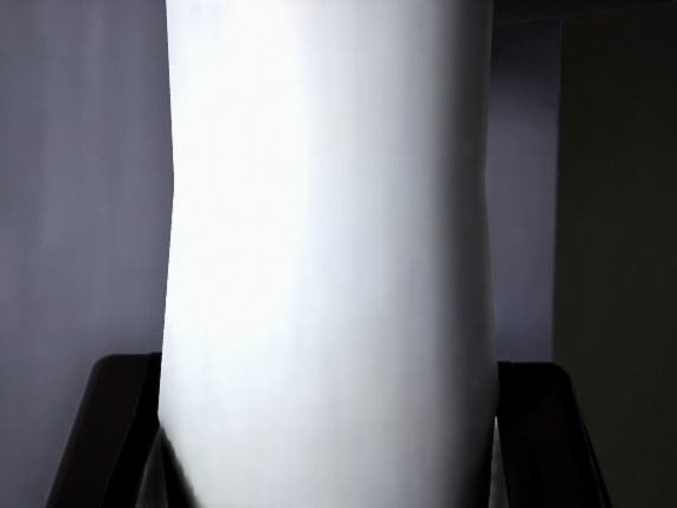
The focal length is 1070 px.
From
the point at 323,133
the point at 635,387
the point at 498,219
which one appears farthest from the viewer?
the point at 635,387

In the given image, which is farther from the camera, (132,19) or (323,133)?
(132,19)

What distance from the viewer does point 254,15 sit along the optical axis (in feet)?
0.23

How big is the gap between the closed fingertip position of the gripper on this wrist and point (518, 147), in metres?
0.06

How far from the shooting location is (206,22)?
0.07 m

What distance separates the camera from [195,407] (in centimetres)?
7.5

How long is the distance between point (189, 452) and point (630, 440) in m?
0.36

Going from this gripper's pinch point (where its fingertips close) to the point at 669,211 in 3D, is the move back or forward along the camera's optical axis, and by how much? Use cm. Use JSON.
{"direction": "forward", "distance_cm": 31.1}

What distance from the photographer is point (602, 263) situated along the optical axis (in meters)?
0.39

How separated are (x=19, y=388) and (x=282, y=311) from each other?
0.05 m

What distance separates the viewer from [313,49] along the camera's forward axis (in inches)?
2.74

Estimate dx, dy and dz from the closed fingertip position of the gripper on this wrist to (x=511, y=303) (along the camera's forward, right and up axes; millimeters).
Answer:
(48, 24, 10)

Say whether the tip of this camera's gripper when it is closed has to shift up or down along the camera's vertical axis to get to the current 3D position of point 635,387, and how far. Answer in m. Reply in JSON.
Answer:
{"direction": "down", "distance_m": 0.034}

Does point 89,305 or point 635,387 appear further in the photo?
point 635,387

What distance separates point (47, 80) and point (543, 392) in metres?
0.06

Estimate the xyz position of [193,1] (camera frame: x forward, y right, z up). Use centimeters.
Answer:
(7.3, -1.0, 1.7)

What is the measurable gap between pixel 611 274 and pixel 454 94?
33.1 centimetres

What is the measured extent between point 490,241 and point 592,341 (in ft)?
0.86

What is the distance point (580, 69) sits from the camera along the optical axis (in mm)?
372

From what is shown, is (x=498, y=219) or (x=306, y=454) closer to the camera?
(x=306, y=454)

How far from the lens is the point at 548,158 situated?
14.4 centimetres

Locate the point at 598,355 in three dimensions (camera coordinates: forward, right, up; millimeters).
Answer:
(391, 96, -37)

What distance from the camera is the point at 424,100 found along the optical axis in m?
0.07

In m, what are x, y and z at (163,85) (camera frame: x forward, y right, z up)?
(0.112, -0.018, 0.018)

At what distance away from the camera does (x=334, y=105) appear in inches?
2.76

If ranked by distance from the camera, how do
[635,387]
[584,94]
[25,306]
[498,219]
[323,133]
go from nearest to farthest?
[323,133] → [25,306] → [498,219] → [584,94] → [635,387]
